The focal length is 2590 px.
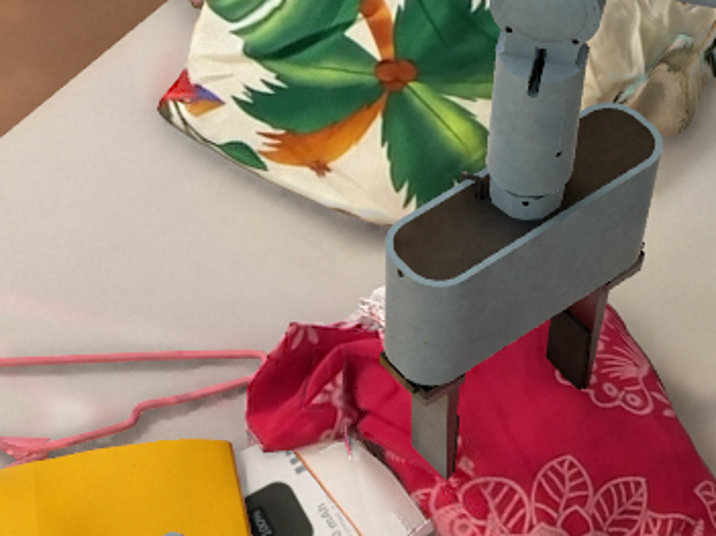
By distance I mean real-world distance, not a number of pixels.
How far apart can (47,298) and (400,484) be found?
257 mm

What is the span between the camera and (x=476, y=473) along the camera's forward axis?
1.402m

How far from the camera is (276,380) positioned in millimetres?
1457

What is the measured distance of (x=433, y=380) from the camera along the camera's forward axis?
1.295 meters

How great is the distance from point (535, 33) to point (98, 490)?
39.2 centimetres

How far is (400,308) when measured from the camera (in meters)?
1.264

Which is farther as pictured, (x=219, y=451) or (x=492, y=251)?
(x=219, y=451)

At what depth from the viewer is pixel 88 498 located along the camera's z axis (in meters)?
1.401

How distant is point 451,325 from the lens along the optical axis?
4.139ft

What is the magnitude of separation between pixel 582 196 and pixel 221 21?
419 mm

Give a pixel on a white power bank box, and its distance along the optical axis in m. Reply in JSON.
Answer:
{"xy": [311, 524], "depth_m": 1.421}

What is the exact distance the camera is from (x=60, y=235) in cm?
158.8

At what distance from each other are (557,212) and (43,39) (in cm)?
159.2

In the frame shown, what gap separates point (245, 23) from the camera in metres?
1.615

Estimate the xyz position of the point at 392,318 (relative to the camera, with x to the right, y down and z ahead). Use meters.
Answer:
(0.017, 0.025, 1.278)

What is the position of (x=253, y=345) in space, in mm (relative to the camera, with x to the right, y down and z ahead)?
(-62, 46, 1537)

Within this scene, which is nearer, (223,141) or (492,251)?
(492,251)
